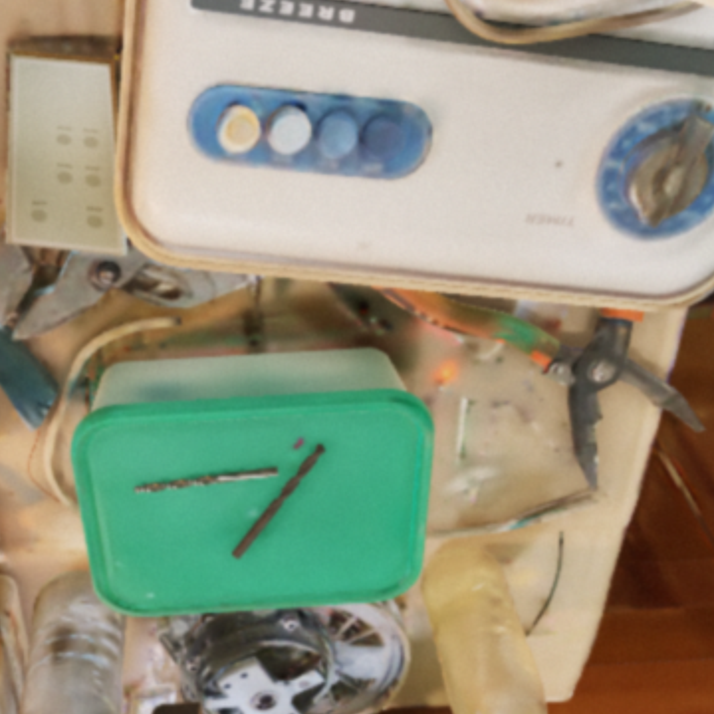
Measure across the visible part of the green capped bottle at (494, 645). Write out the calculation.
True size ≈ 4.7 cm
Edges: (440, 660), (525, 638)
Size in pixels = sqrt((525 - 440)^2 + (660 - 638)^2) = 88 px
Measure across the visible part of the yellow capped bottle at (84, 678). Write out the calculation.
True size ≈ 5.1 cm
Edges: (26, 675), (122, 680)
Size in pixels = sqrt((122 - 26)^2 + (680 - 675)^2) = 96 px
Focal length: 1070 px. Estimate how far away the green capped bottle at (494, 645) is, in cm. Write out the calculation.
Depth = focal length * true size / size in pixels = 1070 * 4.7 / 88 = 57.1 cm
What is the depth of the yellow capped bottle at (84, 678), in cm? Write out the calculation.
Depth = focal length * true size / size in pixels = 1070 * 5.1 / 96 = 56.8 cm
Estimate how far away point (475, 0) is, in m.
0.396
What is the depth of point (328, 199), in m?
0.436
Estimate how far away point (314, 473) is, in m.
0.511
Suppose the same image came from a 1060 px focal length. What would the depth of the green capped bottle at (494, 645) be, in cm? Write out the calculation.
Depth = focal length * true size / size in pixels = 1060 * 4.7 / 88 = 56.6 cm
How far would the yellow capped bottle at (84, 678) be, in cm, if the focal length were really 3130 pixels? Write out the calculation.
Depth = focal length * true size / size in pixels = 3130 * 5.1 / 96 = 166.3 cm
